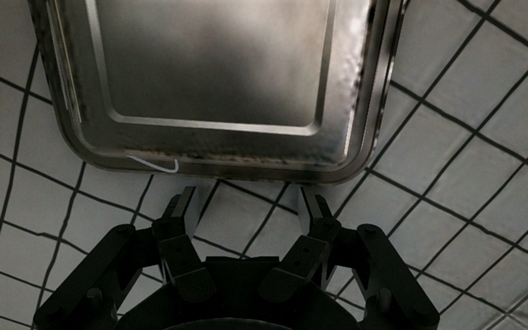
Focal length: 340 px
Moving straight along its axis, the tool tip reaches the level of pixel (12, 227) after 6 mm.
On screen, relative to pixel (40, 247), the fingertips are higher.
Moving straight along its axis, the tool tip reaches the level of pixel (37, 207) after 5 mm.
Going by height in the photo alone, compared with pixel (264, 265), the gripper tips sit higher.
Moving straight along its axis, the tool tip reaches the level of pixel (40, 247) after 7 mm.
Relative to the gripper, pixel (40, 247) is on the left.
